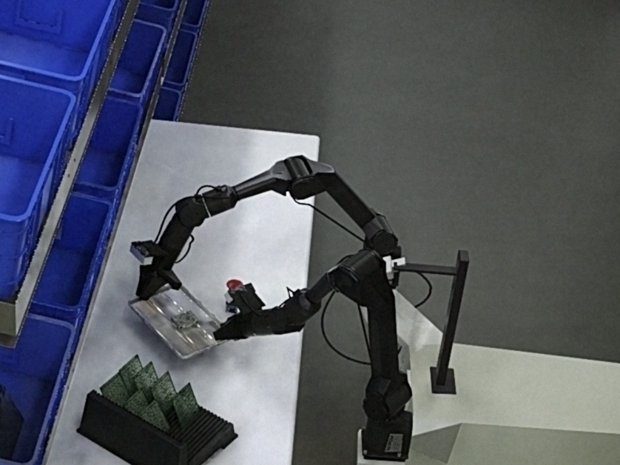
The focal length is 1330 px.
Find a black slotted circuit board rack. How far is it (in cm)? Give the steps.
Location: (177, 455)
Opposite edges: (91, 390), (207, 459)
Apparent size = sqrt((207 - 91)**2 + (459 - 390)**2) = 135 px
Physical size ~ 27.6 cm
Depth = focal length * physical size / apparent size = 1330 * 27.6 / 135 = 271.9 cm
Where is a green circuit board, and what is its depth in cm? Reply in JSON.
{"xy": [184, 412], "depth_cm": 274.1}
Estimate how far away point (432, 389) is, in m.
3.010
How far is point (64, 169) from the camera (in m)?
2.536
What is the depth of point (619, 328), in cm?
435.0
